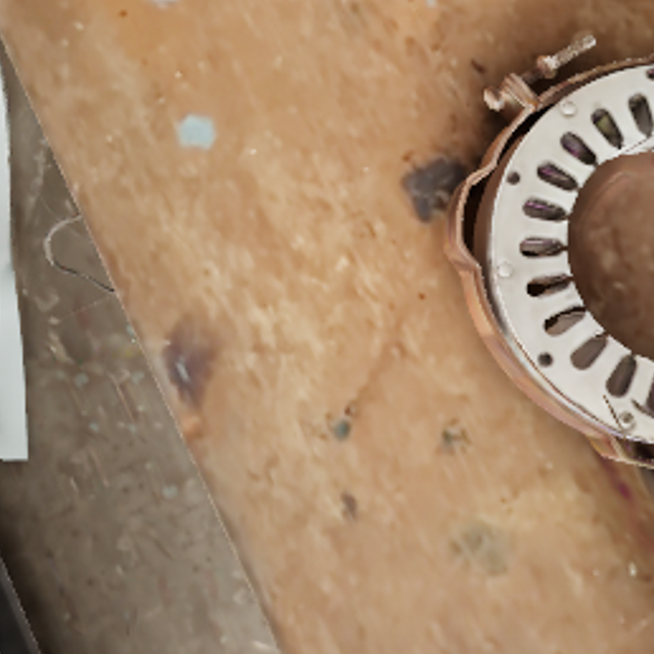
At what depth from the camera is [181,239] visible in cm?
33.9

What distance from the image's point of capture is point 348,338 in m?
0.345

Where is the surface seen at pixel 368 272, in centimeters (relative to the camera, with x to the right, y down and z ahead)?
(1.5, -2.2, 34.9)

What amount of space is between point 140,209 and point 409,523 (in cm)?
15.5

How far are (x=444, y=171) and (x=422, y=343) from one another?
0.069 meters

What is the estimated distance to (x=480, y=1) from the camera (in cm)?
36.6

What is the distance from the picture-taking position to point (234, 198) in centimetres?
34.3

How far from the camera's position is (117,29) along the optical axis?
1.124ft

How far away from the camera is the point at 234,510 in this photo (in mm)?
333

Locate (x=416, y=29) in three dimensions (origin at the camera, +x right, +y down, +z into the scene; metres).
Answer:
(0.036, -0.122, 0.361)

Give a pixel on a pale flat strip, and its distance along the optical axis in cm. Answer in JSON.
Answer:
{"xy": [11, 373], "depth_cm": 79.7}

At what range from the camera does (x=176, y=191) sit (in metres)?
0.340

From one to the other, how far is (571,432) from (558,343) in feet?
0.146

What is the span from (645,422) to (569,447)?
1.35 inches

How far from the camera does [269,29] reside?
13.84 inches
